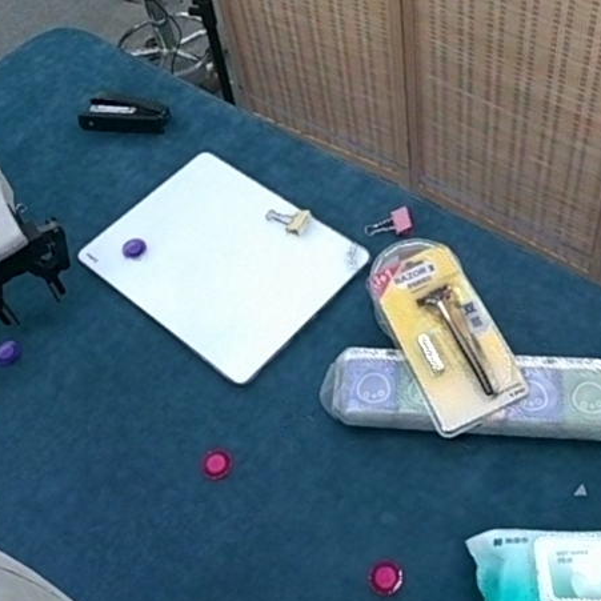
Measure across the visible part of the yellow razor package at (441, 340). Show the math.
Actual size ≈ 10.1 cm
Edges: (402, 360), (490, 316)
Size in pixels = √((490 − 402)² + (360 − 316)²) = 98 px
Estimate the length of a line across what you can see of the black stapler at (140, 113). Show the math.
Actual size ≈ 11.5 cm
Edges: (89, 110), (171, 115)
Size in pixels = √((171 − 89)² + (115 − 110)²) = 82 px
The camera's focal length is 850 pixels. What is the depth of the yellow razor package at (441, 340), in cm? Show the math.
Depth = focal length × actual size ÷ size in pixels = 850 × 10.1 ÷ 98 = 87.6 cm
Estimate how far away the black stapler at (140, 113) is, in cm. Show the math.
Depth = focal length × actual size ÷ size in pixels = 850 × 11.5 ÷ 82 = 119.2 cm
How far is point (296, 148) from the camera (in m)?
1.13
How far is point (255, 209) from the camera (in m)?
1.06
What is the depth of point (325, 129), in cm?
203.6
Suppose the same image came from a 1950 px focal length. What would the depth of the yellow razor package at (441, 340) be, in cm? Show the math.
Depth = focal length × actual size ÷ size in pixels = 1950 × 10.1 ÷ 98 = 201.0 cm
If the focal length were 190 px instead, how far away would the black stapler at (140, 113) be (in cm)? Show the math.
Depth = focal length × actual size ÷ size in pixels = 190 × 11.5 ÷ 82 = 26.6 cm
